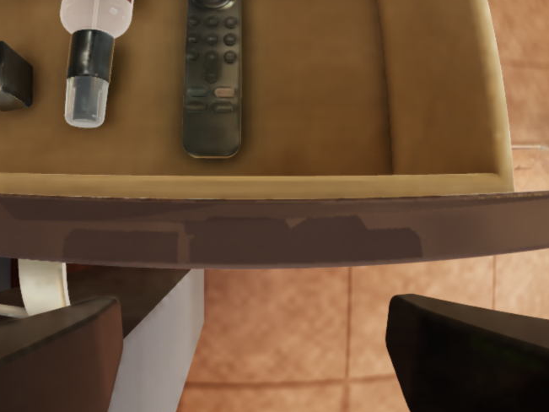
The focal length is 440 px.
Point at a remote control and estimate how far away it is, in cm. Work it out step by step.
Pixel: (203, 40)
Opposite edges: (185, 52), (241, 52)
Size in pixels = 241 - 185 = 56 px
Real size ≈ 3.4 cm
Depth = focal length × real size / size in pixels = 440 × 3.4 / 56 = 26.7 cm
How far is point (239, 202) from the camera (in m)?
0.11
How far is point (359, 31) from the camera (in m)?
0.28
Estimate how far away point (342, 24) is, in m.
0.29
